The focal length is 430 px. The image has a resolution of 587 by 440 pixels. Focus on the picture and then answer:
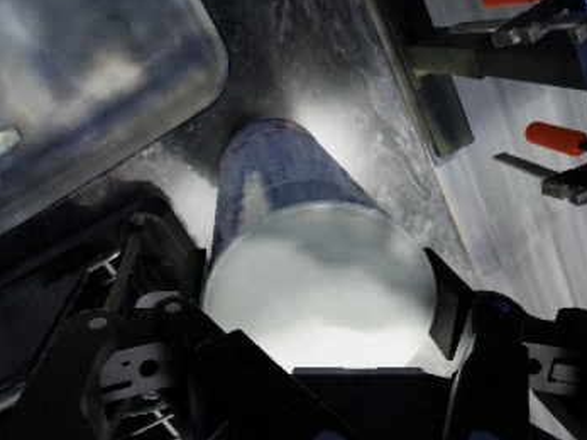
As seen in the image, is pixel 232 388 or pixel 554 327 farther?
pixel 554 327

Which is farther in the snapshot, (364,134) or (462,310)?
(364,134)

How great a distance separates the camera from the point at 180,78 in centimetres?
41.1

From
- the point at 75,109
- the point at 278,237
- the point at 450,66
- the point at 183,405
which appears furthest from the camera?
the point at 450,66

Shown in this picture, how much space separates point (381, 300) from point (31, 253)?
283mm

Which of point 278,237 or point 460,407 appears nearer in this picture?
point 460,407

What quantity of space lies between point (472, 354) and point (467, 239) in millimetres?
1383

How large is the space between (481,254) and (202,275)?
1424mm

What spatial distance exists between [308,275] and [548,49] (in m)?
0.63

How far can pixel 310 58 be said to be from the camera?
0.29 metres

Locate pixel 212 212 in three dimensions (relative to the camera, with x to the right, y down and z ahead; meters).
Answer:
(-0.063, -0.005, 0.319)

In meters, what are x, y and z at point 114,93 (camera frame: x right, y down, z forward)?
(-0.180, -0.125, 0.409)

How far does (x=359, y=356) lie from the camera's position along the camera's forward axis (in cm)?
14.8

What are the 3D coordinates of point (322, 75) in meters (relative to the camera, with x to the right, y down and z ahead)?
(0.017, -0.097, 0.297)

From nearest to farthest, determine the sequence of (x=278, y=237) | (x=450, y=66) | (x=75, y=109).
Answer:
(x=278, y=237)
(x=75, y=109)
(x=450, y=66)

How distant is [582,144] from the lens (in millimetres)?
606

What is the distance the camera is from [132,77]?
1.335 feet

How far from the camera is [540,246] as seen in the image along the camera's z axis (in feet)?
4.73

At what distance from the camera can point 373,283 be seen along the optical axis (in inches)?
5.45

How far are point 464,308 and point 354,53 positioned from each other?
21.3 centimetres

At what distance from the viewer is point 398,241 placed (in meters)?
0.13

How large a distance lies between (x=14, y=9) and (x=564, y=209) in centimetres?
148.7

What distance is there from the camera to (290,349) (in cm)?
14.4
